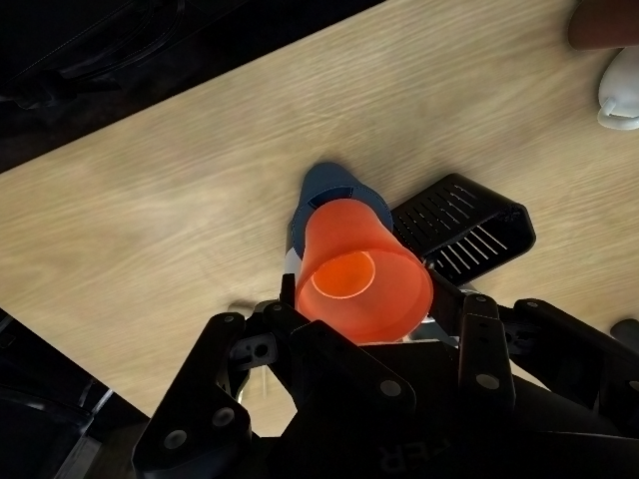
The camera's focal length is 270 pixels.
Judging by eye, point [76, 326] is 41.1 centimeters from the camera.
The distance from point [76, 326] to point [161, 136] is 34.0 centimeters.
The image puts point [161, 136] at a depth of 28.8 centimeters.
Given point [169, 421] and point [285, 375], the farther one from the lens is point [285, 375].
